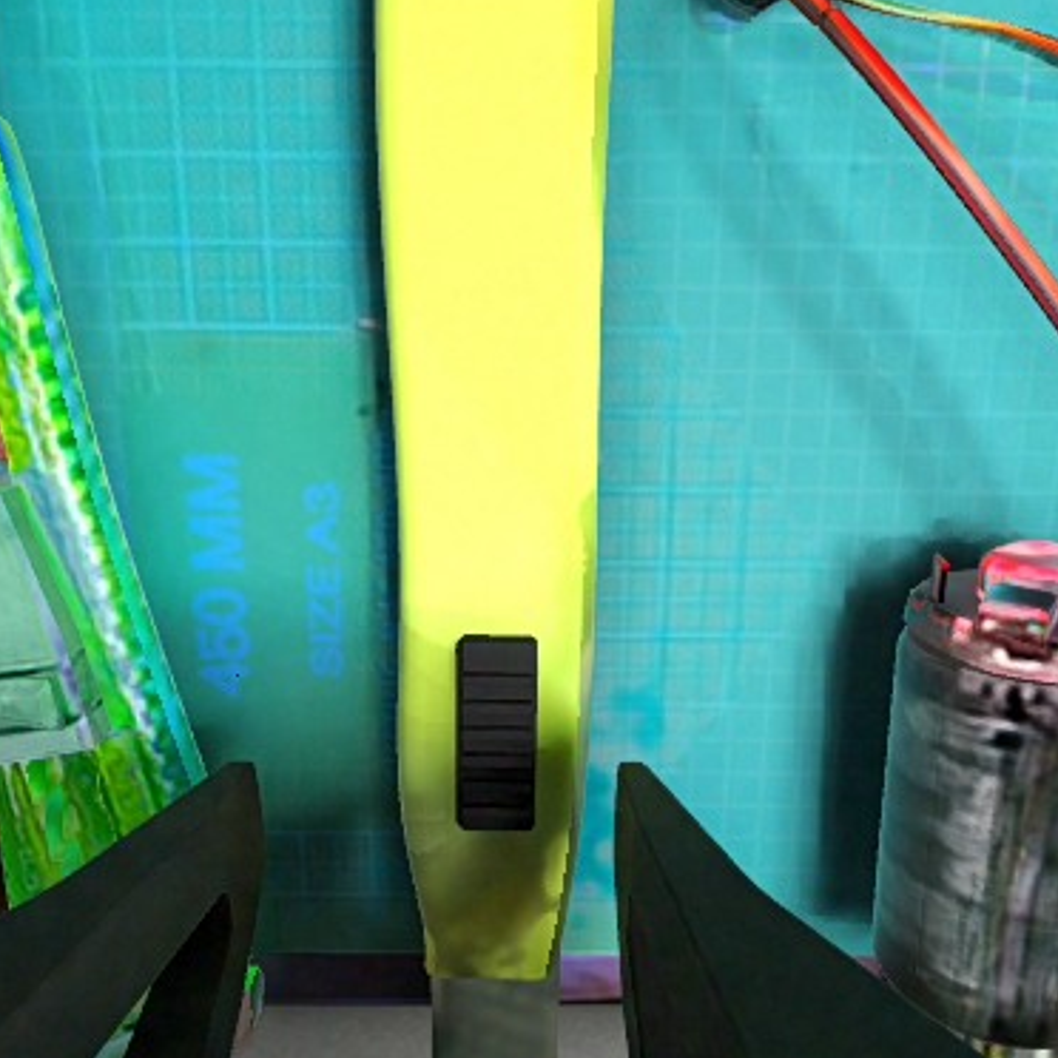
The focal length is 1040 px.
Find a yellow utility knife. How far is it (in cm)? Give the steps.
Pixel: (524, 433)
Opposite edges: (398, 534), (596, 534)
Size in pixels = 596 - 398 = 198 px
Actual size ≈ 2.4 cm
Depth = focal length * actual size / size in pixels = 1040 * 2.4 / 198 = 12.6 cm
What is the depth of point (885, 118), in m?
0.123
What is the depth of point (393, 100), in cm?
11.0
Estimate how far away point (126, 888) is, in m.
0.083
